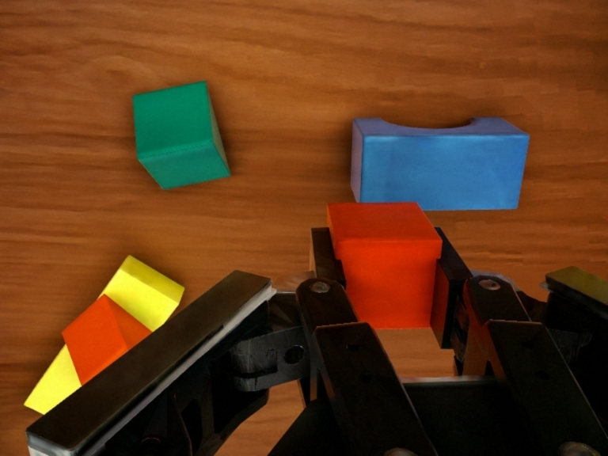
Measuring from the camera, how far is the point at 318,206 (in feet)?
0.761

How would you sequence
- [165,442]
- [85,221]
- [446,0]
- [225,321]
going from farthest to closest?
[85,221], [446,0], [225,321], [165,442]

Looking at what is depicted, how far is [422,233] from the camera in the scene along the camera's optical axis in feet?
0.490

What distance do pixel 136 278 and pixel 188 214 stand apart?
0.114 ft

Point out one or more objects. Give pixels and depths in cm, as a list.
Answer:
- green block (171, 148): 19.8 cm
- blue arch block (419, 172): 19.6 cm
- long yellow block (150, 302): 23.1 cm
- red cube (386, 267): 14.9 cm

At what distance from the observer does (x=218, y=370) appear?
12.1 cm

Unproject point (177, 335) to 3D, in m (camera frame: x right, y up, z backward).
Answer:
(-0.024, -0.020, -0.102)

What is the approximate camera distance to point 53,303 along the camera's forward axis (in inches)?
9.71

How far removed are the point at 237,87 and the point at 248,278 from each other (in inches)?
4.33

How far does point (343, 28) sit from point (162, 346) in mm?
148

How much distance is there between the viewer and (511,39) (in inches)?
8.14

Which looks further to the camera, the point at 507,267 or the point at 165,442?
the point at 507,267

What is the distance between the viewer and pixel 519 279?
252 mm

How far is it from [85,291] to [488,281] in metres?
0.186

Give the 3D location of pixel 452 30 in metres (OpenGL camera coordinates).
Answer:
(0.057, 0.075, -0.204)

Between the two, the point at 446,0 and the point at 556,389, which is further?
the point at 446,0

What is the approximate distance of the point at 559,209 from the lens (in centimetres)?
23.8

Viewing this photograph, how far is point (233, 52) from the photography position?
204mm
